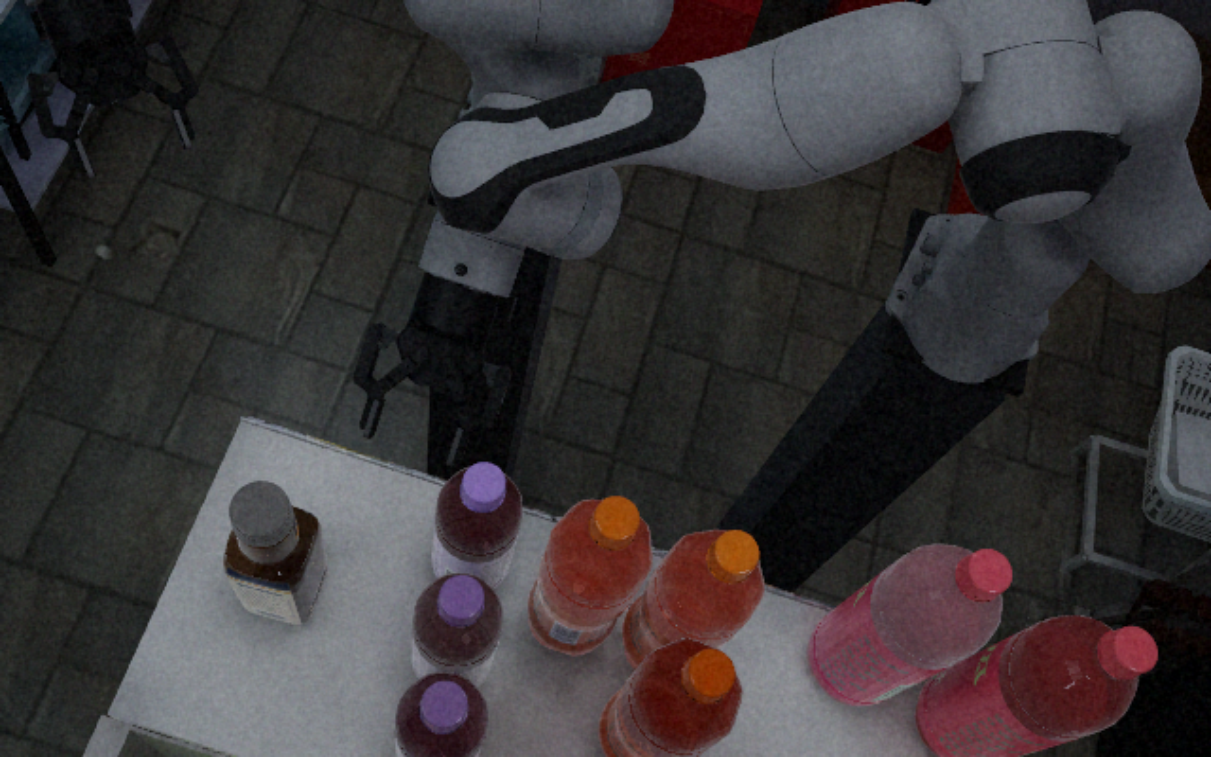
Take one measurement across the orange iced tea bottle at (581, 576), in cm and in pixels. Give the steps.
True span ≈ 7.2 cm
Edge pixels: (541, 559), (633, 599)
Apparent span = √((633 − 541)² + (599 − 559)²) = 100 px
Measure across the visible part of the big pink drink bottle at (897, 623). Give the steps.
True span ≈ 8.0 cm
Edge pixels: (869, 581), (933, 675)
Apparent span = √((933 − 869)² + (675 − 581)²) = 114 px
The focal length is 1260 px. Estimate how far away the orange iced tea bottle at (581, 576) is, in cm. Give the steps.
Depth = focal length × true span ÷ apparent span = 1260 × 7.2 ÷ 100 = 90.7 cm
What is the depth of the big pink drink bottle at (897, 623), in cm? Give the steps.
Depth = focal length × true span ÷ apparent span = 1260 × 8.0 ÷ 114 = 88.4 cm
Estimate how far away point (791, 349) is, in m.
2.912
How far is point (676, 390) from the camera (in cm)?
282.7
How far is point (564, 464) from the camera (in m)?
2.717
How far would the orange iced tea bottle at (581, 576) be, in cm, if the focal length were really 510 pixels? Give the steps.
Depth = focal length × true span ÷ apparent span = 510 × 7.2 ÷ 100 = 36.7 cm
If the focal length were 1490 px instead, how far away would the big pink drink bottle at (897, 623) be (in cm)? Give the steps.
Depth = focal length × true span ÷ apparent span = 1490 × 8.0 ÷ 114 = 104.6 cm
